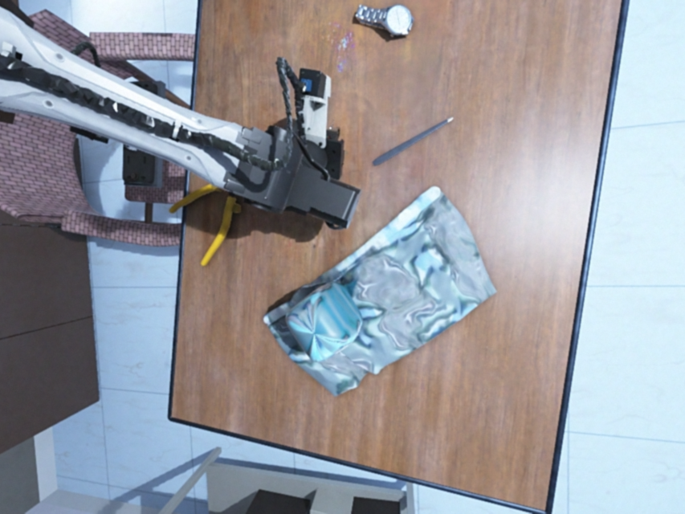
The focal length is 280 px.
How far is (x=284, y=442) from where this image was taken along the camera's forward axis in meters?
0.56

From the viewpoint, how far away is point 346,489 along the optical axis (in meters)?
1.25

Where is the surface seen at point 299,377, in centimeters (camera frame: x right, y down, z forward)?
(-8.6, 23.7, 54.4)

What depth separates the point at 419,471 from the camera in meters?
0.51

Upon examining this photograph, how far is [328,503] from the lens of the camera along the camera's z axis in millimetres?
1198

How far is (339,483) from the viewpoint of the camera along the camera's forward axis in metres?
1.27

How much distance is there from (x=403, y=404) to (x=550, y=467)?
25.1cm

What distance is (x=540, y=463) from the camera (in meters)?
0.47

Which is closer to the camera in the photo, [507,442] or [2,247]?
[507,442]

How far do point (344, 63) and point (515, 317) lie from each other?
52.9 centimetres

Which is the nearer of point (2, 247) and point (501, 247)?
point (501, 247)

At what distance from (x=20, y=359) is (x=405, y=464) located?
5.772 ft

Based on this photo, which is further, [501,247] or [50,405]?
[50,405]

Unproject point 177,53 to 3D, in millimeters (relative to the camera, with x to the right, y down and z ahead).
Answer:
(-499, -612, 821)

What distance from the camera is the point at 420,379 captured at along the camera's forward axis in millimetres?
501

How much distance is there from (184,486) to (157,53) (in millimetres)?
1718

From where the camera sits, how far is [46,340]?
133.5 centimetres
